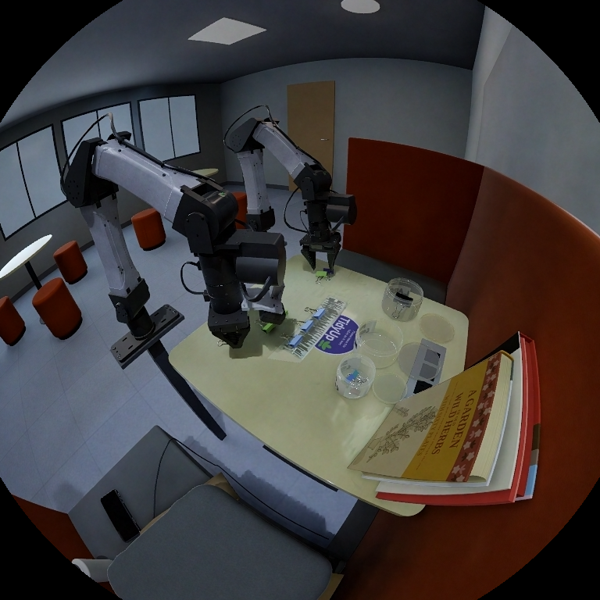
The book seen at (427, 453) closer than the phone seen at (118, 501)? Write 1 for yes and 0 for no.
1
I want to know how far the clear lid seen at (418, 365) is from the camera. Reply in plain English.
It's roughly 0.457 meters from the lens.
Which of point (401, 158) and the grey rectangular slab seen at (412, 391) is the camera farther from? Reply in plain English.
Point (401, 158).
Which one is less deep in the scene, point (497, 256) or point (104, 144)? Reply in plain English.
Looks like point (104, 144).
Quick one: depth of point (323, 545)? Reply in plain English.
The depth is 0.600 meters.
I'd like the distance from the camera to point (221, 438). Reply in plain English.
Roughly 0.963 meters from the viewpoint.
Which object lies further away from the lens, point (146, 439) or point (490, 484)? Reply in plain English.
Point (146, 439) is deeper.
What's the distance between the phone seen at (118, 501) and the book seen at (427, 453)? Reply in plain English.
About 0.806 meters, straight-line.
